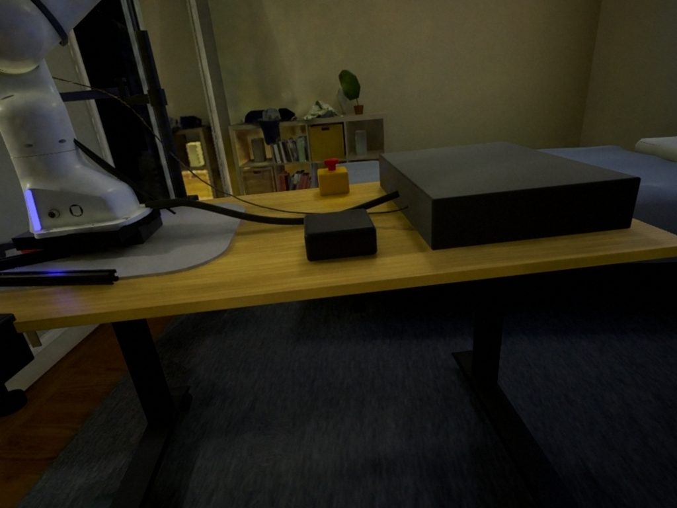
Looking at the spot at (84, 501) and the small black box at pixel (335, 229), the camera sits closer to the small black box at pixel (335, 229).
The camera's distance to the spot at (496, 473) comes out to 107.4 centimeters.
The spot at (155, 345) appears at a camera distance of 177.7 centimeters.
